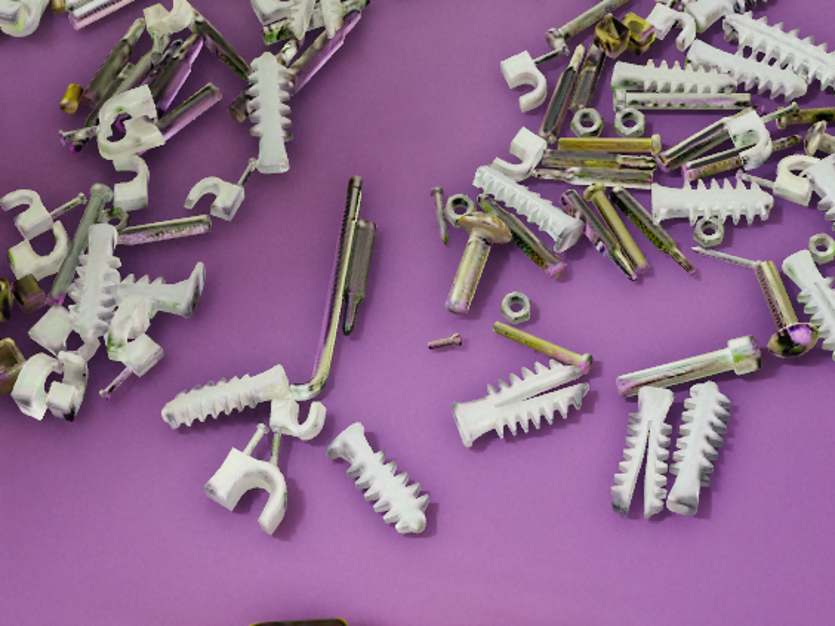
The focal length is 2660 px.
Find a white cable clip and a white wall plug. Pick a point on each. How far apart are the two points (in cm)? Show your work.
White cable clip: at (62, 404), depth: about 62.5 cm
White wall plug: at (785, 77), depth: about 65.9 cm
Gap across the image: about 19.1 cm
Depth gap = 65.9 - 62.5 = 3.4 cm
Total distance = sqrt(gap across the image^2 + depth gap^2) = sqrt(19.1^2 + 3.4^2) = 19.4 cm
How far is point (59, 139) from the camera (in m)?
0.66
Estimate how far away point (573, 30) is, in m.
0.67
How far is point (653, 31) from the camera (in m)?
0.67
